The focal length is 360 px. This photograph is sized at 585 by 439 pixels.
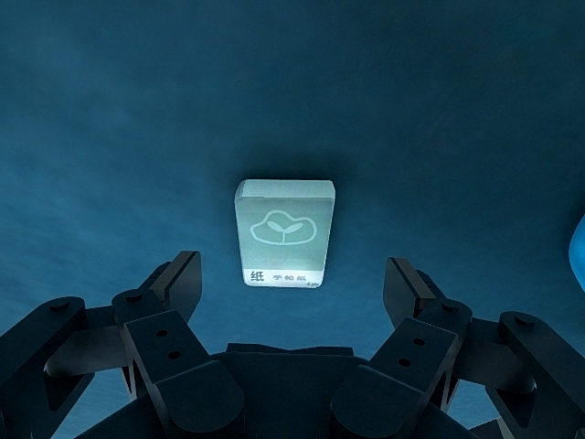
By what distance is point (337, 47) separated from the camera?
160 millimetres

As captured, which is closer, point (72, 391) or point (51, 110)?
point (72, 391)

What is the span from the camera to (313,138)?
0.191 m

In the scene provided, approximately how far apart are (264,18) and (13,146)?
0.157 metres

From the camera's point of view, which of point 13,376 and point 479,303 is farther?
point 479,303

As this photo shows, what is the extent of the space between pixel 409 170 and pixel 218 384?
0.171 metres

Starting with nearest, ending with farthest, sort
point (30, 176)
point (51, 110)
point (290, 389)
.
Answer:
point (290, 389) → point (51, 110) → point (30, 176)

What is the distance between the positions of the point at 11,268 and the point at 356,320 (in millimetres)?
274

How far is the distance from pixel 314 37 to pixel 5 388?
6.20 inches

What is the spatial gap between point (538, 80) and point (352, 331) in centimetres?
23.2

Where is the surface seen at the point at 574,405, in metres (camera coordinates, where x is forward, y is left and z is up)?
(0.072, -0.056, -0.037)

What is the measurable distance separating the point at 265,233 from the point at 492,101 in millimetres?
136

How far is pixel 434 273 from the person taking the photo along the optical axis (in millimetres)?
263

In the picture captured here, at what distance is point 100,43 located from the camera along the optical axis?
16.2 cm

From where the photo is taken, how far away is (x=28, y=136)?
19.5 centimetres

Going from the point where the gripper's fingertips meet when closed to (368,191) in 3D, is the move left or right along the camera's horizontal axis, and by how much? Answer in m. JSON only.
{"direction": "right", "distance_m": 0.045}

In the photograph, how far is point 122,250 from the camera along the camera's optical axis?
254 millimetres

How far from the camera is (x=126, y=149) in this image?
7.82 inches

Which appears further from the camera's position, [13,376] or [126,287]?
[126,287]

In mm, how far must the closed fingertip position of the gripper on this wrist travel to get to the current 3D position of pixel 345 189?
78

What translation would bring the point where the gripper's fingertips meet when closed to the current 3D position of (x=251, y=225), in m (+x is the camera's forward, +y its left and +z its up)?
(0.054, 0.024, 0.019)

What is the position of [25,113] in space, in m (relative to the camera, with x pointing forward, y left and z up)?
(0.186, 0.138, 0.055)

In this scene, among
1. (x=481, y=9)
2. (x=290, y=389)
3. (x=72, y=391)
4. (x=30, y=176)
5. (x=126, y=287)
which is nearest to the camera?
(x=290, y=389)

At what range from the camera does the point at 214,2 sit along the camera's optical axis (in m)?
0.149

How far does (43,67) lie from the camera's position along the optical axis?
169 millimetres

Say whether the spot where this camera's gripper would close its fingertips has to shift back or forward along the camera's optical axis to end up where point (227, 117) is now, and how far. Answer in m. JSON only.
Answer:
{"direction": "forward", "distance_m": 0.029}

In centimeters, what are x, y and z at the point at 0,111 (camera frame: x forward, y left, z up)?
(18.5, 15.0, 5.6)
